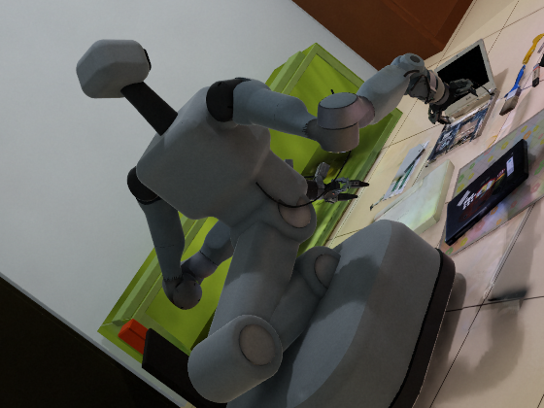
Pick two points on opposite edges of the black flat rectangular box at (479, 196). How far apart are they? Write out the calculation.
Real size ~ 30.2 cm
Opposite edges: (445, 227), (527, 156)
Apparent size = sqrt((527 - 445)**2 + (227 - 156)**2) = 108 px
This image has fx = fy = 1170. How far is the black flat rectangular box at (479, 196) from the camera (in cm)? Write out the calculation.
Depth = focal length * real size / apparent size = 1170 * 30.2 / 108 = 327.2 cm
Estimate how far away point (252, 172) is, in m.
2.88
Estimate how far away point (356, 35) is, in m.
4.64
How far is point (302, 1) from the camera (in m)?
4.66
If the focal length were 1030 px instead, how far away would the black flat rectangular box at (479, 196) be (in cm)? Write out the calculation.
Depth = focal length * real size / apparent size = 1030 * 30.2 / 108 = 288.0 cm
